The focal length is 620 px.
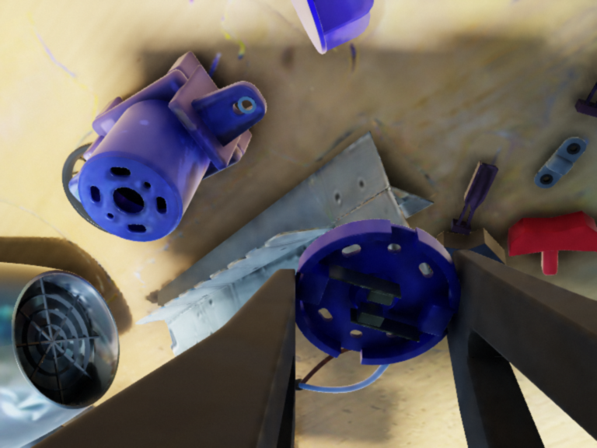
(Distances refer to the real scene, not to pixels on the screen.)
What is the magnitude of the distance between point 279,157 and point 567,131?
87mm

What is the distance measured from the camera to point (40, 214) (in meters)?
0.237

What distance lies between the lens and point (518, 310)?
7.4 cm

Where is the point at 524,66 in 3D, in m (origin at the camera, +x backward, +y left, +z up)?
(-0.170, -0.062, 0.043)

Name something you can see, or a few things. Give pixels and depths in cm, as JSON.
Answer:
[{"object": "blue-purple motor housing", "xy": [185, 142], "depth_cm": 17.0}, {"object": "blue round motor end cap", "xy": [367, 274], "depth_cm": 10.0}, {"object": "small cord clamp", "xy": [558, 164], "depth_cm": 18.2}, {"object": "red switch button", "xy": [554, 236], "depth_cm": 19.2}]

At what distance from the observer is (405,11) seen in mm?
167

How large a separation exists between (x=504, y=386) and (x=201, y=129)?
110 millimetres

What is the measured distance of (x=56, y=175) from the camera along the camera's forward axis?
0.733 ft

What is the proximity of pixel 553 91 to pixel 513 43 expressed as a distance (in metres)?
0.019

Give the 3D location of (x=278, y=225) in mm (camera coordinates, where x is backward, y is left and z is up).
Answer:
(-210, 7, -1)

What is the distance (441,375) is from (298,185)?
10.5 cm

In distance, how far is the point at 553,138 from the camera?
7.16 inches

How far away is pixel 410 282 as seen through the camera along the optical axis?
10.0cm

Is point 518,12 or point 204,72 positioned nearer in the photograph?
point 518,12

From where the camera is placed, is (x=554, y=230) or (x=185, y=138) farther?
(x=554, y=230)

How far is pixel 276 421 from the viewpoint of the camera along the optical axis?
0.199ft

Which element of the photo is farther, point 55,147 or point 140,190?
point 55,147

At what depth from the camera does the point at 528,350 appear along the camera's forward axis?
2.82 inches
